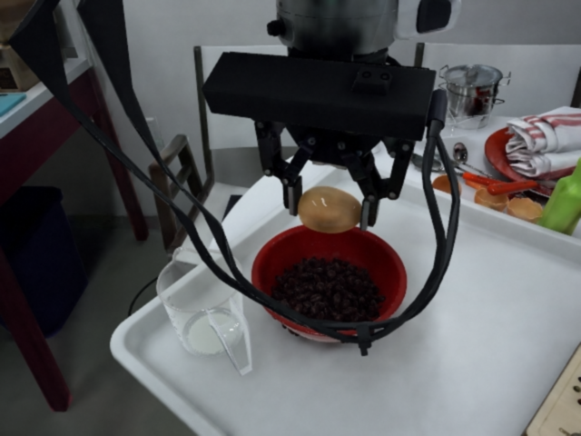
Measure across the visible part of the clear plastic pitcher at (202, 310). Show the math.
Physical size ~ 12.4 cm
Endpoints: (161, 272), (253, 358)
Size in pixels = sqrt((253 - 161)**2 + (358 - 272)**2) = 126 px
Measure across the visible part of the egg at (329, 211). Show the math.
Physical size ~ 4.5 cm
Endpoints: (329, 186), (329, 233)
Size in pixels = 233 - 186 = 47 px
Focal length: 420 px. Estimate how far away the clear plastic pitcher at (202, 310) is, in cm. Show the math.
Distance = focal length * physical size / size in pixels = 420 * 12.4 / 126 = 41.3 cm
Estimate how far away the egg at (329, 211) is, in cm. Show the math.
Distance = focal length * physical size / size in pixels = 420 * 4.5 / 47 = 40.2 cm
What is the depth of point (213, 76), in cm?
25.9
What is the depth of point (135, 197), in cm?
161.3
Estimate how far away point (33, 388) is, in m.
1.214
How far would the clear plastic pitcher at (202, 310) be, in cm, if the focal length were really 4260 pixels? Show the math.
Distance = focal length * physical size / size in pixels = 4260 * 12.4 / 126 = 419.2 cm
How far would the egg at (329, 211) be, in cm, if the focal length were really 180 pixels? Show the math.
Distance = focal length * physical size / size in pixels = 180 * 4.5 / 47 = 17.2 cm
